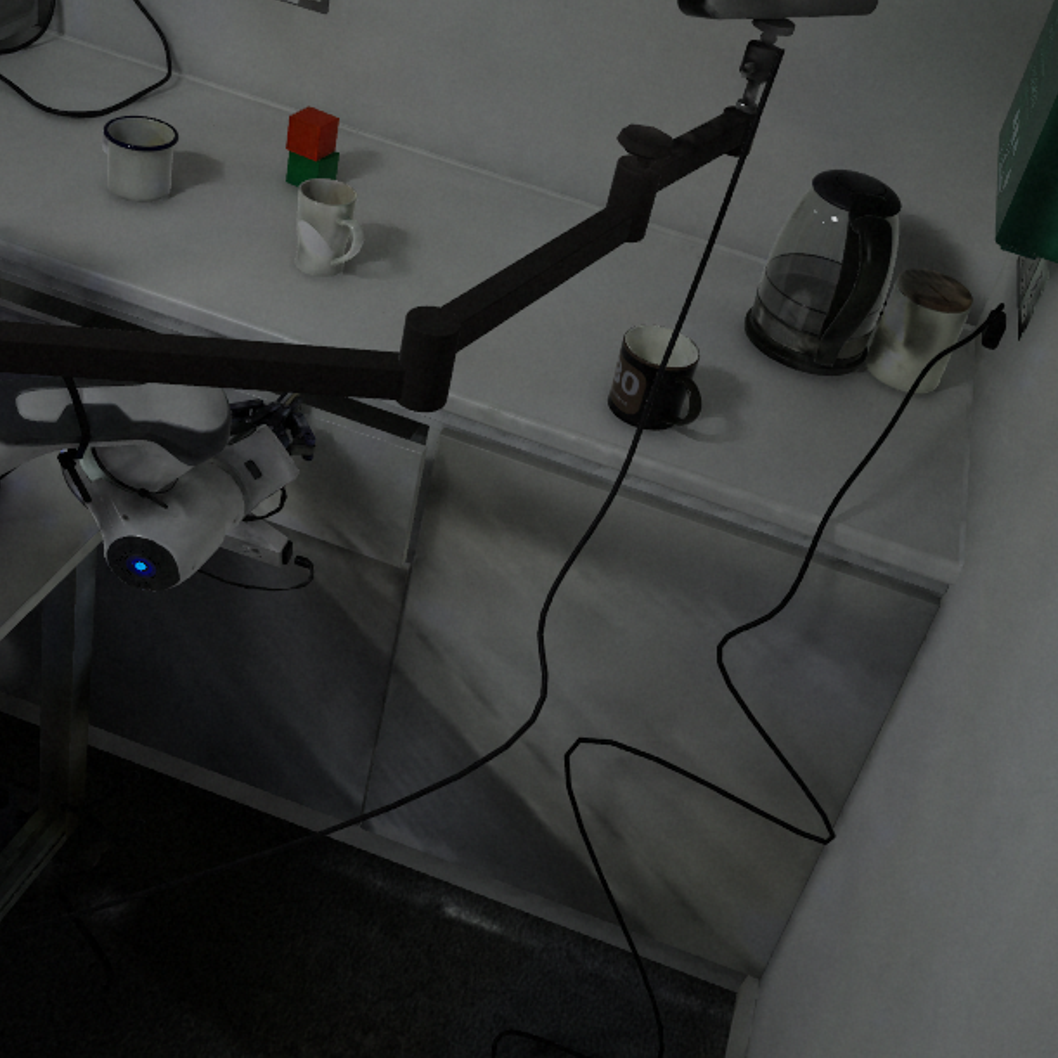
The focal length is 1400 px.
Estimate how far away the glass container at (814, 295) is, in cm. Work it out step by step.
Real size ≈ 23.8 cm
Edges: (797, 351), (868, 175)
Size in pixels = √((868 − 797)² + (351 − 175)²) = 190 px
Depth = focal length × real size ÷ size in pixels = 1400 × 23.8 ÷ 190 = 175.4 cm
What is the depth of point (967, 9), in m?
1.80
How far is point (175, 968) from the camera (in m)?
1.91
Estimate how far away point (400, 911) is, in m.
2.06
